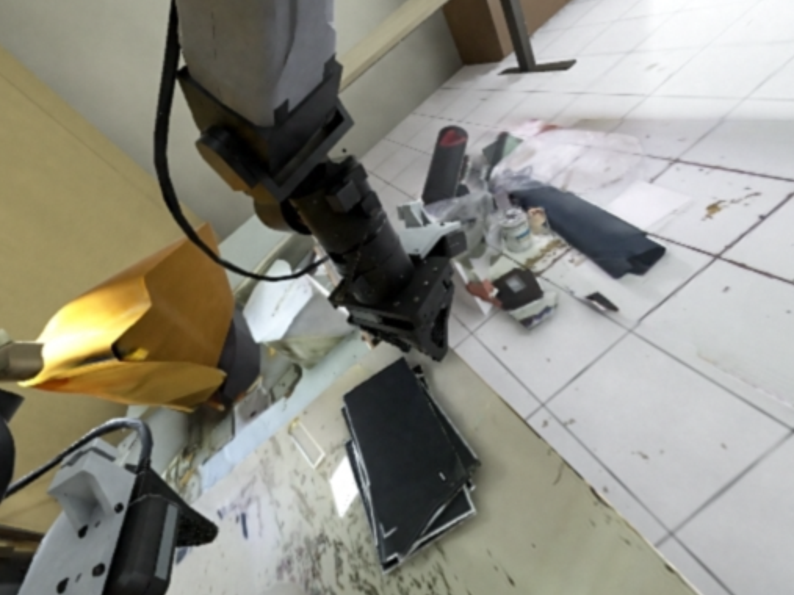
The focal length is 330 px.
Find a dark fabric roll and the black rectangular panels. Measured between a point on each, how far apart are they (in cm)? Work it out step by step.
Dark fabric roll: at (561, 212), depth ~ 118.0 cm
Black rectangular panels: at (406, 462), depth ~ 26.4 cm
Difference in the image plane ~ 77.5 cm
Depth difference = 118.0 - 26.4 = 91.6 cm
Total distance = sqrt(difference in the image plane**2 + depth difference**2) = sqrt(77.5**2 + 91.6**2) = 120.0 cm
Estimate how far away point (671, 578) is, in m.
0.169
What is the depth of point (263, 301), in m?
0.427
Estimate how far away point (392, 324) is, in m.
0.262
